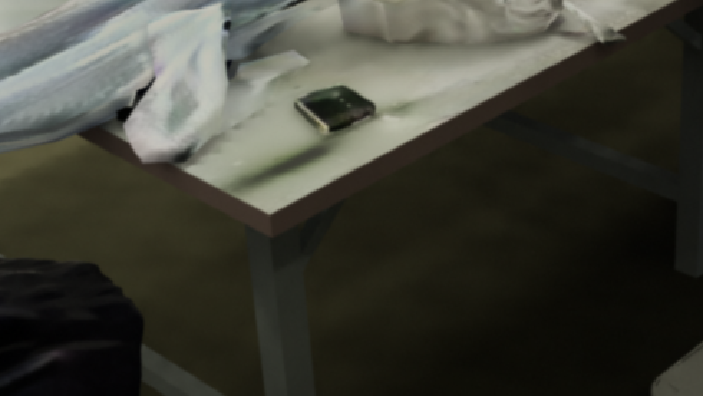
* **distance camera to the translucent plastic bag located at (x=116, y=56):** 186 cm
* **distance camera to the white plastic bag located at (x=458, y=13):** 198 cm
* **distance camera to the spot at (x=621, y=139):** 334 cm
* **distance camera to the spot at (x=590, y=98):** 352 cm
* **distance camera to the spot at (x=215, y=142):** 182 cm
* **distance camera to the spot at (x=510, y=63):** 195 cm
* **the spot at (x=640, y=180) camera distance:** 287 cm
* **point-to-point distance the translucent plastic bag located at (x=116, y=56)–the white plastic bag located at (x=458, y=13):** 45 cm
